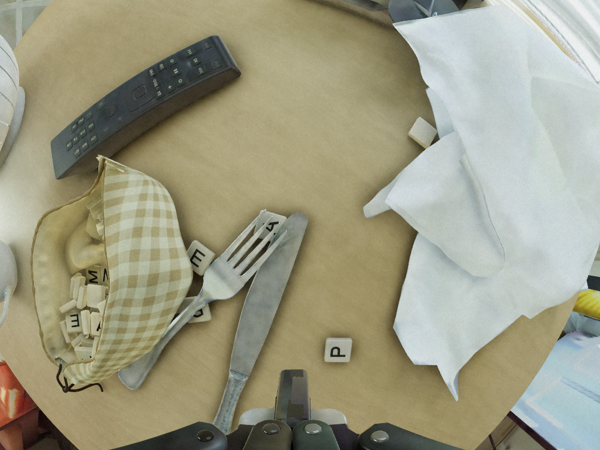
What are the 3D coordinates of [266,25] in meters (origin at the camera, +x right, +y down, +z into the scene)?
(-0.029, -0.174, 0.184)

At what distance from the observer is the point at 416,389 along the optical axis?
17.9 cm

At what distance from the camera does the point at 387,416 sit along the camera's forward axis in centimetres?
17.9

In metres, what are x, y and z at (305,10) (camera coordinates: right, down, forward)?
(0.005, -0.194, 0.184)

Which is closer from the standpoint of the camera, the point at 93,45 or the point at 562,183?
the point at 562,183

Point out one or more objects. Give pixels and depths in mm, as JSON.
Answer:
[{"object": "checkered bag", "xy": [151, 305], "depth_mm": 145}, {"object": "crumpled white sheet", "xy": [475, 256], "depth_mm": 149}, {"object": "tile", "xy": [341, 354], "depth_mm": 174}, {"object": "silver knife", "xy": [253, 335], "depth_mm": 173}]

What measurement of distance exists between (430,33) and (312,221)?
0.146m

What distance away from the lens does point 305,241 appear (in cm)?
18.1

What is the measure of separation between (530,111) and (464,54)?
0.171ft

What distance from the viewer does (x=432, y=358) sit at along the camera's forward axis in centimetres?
16.1

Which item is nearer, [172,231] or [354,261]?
[172,231]

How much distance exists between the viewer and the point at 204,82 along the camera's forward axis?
0.167 metres

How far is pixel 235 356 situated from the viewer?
17.3 cm

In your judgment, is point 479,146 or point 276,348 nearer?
point 479,146

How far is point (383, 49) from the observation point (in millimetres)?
184

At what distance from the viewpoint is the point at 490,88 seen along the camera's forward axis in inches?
4.59

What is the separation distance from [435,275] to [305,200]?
108mm

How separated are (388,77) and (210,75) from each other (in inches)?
5.49
